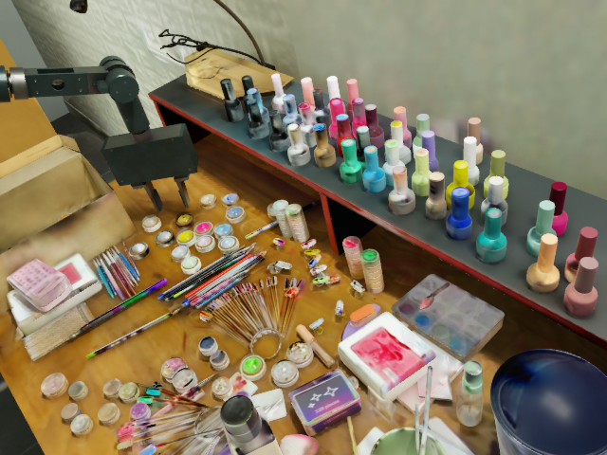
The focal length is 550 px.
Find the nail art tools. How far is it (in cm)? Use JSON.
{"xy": [153, 428], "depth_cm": 77.5}
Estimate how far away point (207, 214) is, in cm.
113.5
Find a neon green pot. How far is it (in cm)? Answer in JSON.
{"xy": [253, 367], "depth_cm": 82.0}
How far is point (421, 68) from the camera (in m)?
0.91
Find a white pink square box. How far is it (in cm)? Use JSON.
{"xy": [378, 356], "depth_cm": 76.2}
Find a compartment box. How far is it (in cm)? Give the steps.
Pixel: (464, 315)
Opposite edges: (409, 290), (488, 341)
Apparent size = √((488 − 409)² + (341 − 290)²) = 94 px
Actual size ≈ 13.8 cm
Distance = focal length × actual size ÷ apparent size = 550 × 13.8 ÷ 94 = 80.7 cm
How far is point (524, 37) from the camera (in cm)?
73.3
